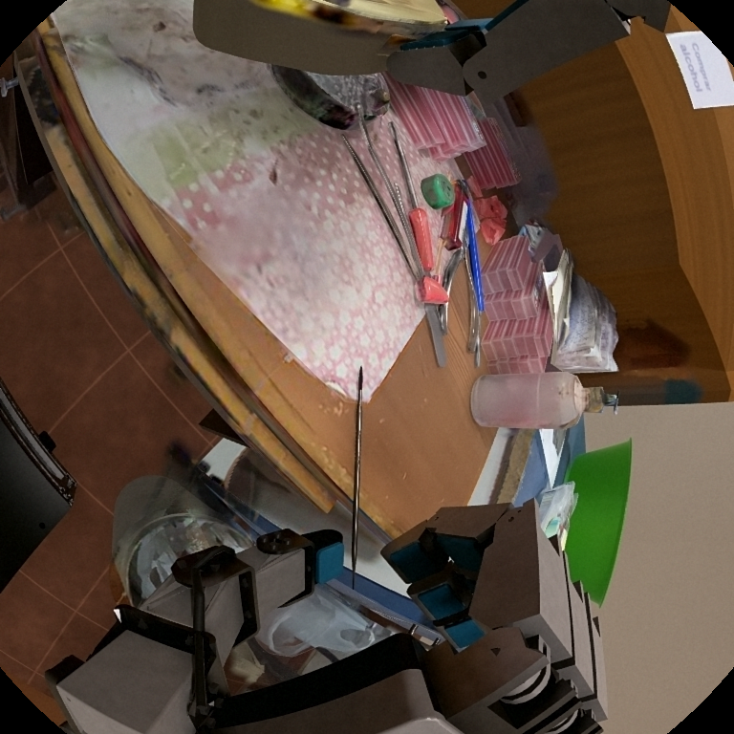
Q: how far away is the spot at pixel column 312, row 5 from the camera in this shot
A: 5.0 cm.
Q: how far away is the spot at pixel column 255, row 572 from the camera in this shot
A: 11.4 cm.
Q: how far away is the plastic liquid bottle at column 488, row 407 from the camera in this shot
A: 26.2 cm.
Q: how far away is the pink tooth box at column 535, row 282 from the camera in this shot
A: 28.4 cm.
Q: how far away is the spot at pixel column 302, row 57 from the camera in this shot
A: 7.4 cm.
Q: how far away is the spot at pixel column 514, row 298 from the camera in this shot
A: 28.1 cm.
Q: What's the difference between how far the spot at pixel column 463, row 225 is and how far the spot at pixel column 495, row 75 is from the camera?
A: 19.9 cm.
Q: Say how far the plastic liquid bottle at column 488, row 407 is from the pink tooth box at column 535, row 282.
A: 13.5 cm.
